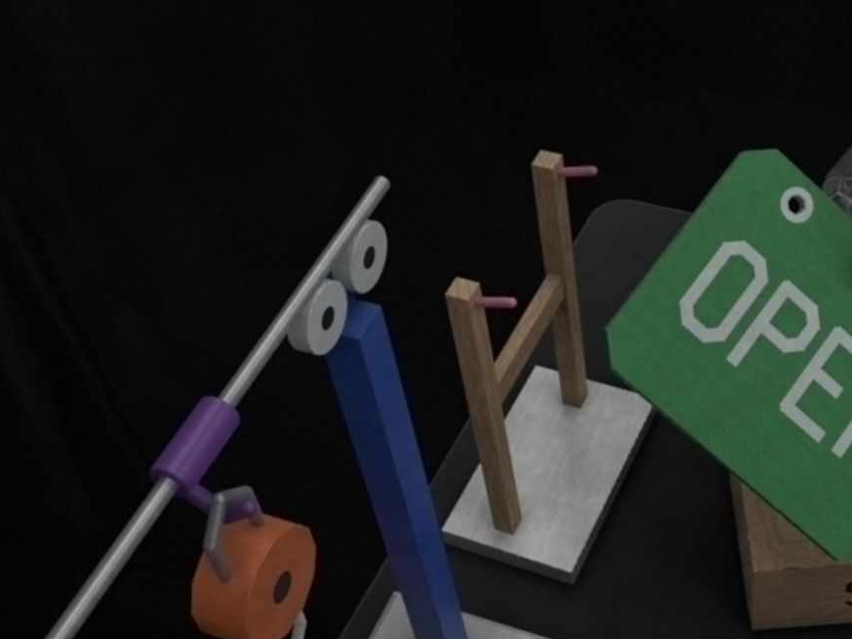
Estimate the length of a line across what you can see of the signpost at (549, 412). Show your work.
Real size ≈ 23.3 cm
Edges: (547, 576), (554, 153)
Size in the image = √((554 - 547)² + (576 - 153)²) = 423 px
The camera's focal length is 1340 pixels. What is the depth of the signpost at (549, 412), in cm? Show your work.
Depth = focal length × real size / size in the image = 1340 × 23.3 / 423 = 73.8 cm
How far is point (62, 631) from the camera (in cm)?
37.4
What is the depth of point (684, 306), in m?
0.61
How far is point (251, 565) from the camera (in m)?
0.45
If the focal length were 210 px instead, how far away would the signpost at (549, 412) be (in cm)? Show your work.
Depth = focal length × real size / size in the image = 210 × 23.3 / 423 = 11.6 cm
